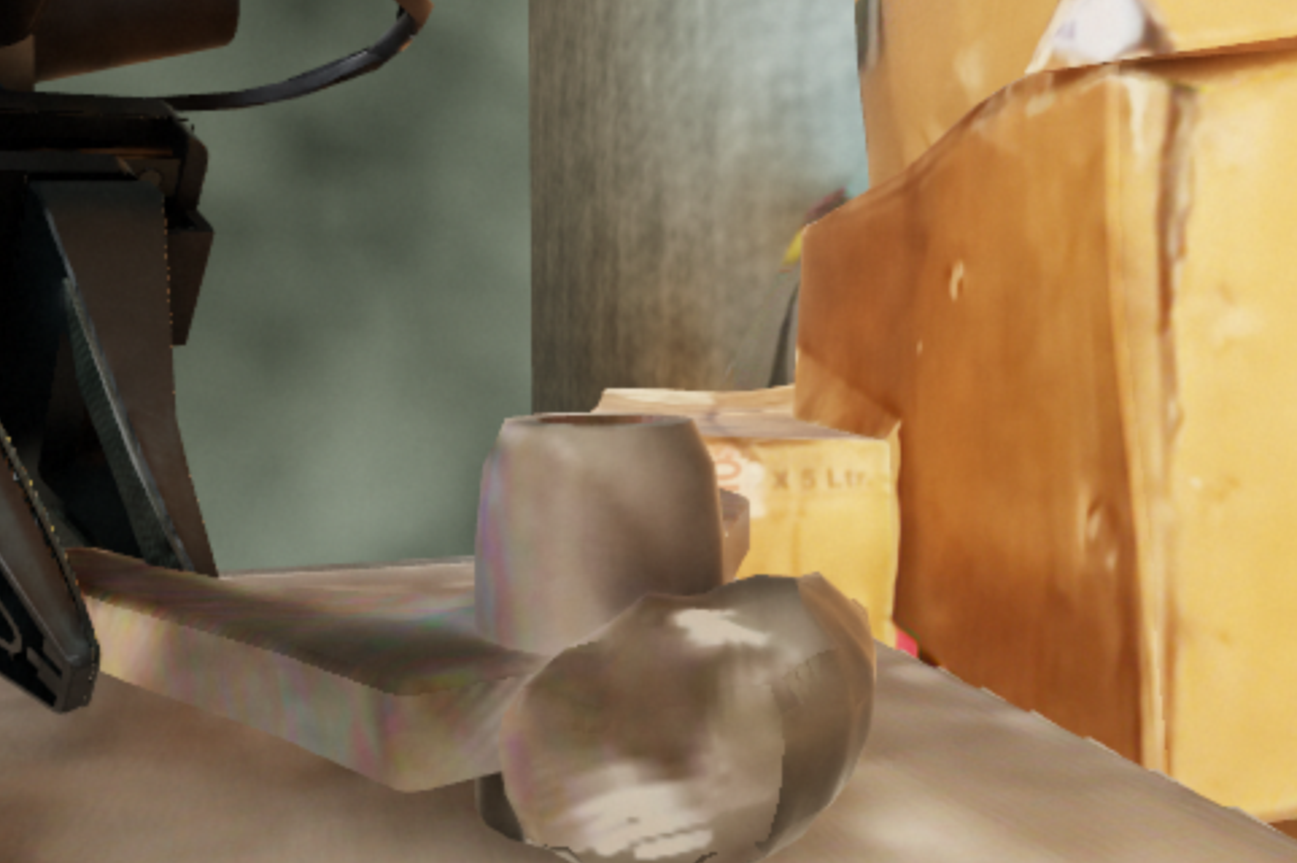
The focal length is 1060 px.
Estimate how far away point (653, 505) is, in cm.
12.4
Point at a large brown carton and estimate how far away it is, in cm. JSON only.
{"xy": [1114, 424], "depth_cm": 53.6}
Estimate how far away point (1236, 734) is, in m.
0.526
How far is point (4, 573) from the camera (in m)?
0.149
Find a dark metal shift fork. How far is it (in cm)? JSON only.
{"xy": [581, 729], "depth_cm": 10.4}
